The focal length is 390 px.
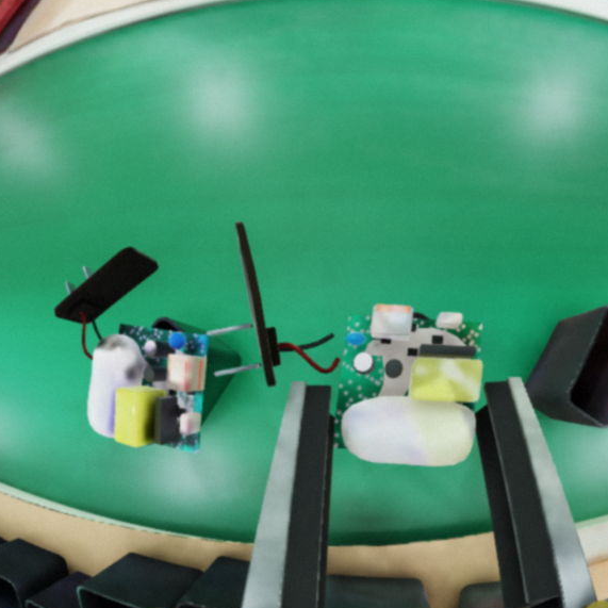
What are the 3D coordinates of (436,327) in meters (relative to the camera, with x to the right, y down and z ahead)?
(0.045, 0.008, 0.129)

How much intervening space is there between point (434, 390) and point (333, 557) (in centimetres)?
12.8

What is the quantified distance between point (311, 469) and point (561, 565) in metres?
0.067

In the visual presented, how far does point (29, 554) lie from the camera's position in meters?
0.182

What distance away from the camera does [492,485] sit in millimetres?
99

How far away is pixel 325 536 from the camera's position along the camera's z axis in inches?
3.79

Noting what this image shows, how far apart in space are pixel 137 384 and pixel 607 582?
276 mm

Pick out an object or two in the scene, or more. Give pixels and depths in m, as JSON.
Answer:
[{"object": "brown cardboard", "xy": [75, 544], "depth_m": 0.195}, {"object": "circuit board", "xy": [393, 354], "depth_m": 0.129}]

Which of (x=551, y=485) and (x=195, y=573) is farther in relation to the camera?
(x=195, y=573)

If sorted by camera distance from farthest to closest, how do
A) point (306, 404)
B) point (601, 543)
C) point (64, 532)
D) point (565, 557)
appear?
point (64, 532) > point (601, 543) > point (306, 404) > point (565, 557)

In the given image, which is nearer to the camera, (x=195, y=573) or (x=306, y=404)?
(x=306, y=404)

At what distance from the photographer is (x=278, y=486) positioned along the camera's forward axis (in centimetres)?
9.3

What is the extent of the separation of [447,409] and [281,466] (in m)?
0.050

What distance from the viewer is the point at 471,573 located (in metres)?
0.160

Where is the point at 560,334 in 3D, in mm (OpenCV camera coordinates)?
(133, 17, 174)

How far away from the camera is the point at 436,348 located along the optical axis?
0.383 ft

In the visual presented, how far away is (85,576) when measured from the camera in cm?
18.6

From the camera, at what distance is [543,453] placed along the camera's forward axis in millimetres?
87
